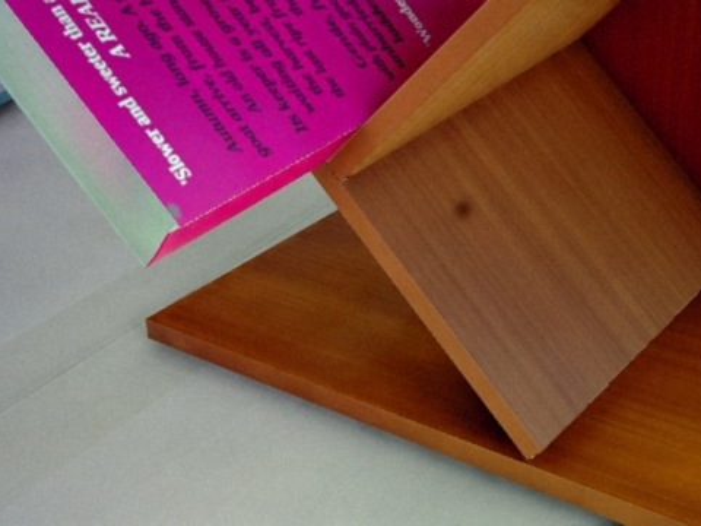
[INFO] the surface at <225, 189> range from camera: 0.39 m
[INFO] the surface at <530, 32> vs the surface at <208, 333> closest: the surface at <530, 32>
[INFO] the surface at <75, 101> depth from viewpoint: 0.38 m
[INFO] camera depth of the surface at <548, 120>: 0.53 m
